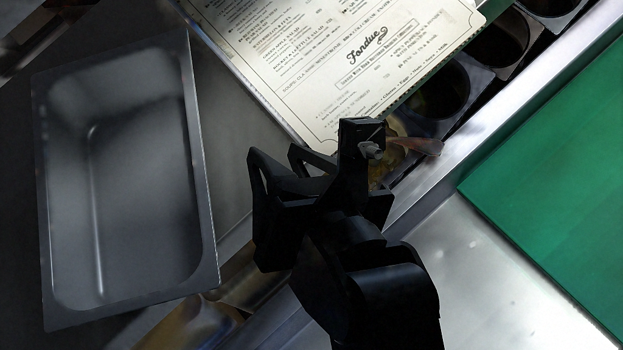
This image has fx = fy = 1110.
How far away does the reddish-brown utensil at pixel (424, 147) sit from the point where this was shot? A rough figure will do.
133 cm
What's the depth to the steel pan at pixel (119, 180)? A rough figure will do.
105 cm
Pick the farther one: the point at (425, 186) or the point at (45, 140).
the point at (425, 186)
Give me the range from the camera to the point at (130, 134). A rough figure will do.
107 cm
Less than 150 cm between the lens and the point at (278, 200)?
yes
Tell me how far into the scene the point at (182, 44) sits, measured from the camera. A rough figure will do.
101 cm
